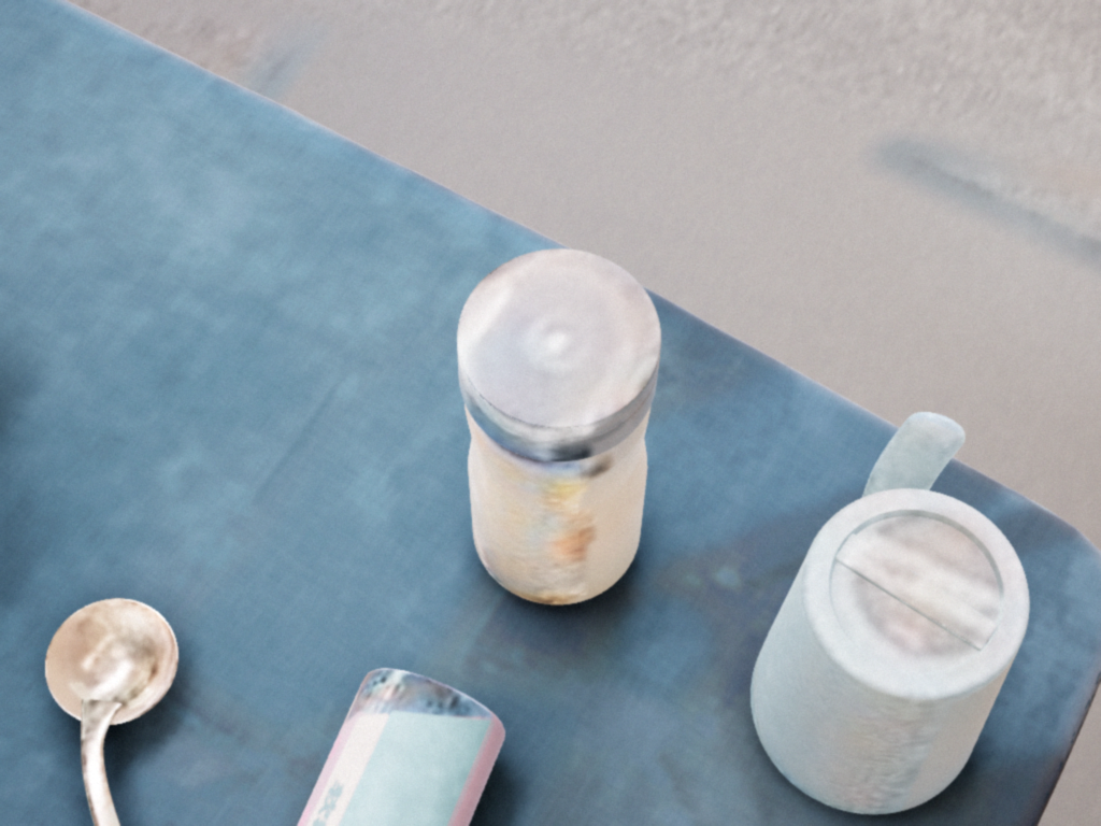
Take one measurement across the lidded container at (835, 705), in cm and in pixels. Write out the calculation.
True size: about 6.5 cm
Opposite edges: (799, 568), (1008, 670)
Size in pixels = sqrt((1008 - 799)^2 + (670 - 568)^2) = 233 px
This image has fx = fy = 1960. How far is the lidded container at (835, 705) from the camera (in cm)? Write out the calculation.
Distance = focal length * true size / size in pixels = 1960 * 6.5 / 233 = 54.7 cm
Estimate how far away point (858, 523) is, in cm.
57.7
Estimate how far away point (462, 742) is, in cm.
61.0
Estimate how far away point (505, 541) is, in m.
0.635
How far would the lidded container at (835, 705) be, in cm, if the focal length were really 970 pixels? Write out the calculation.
Distance = focal length * true size / size in pixels = 970 * 6.5 / 233 = 27.1 cm
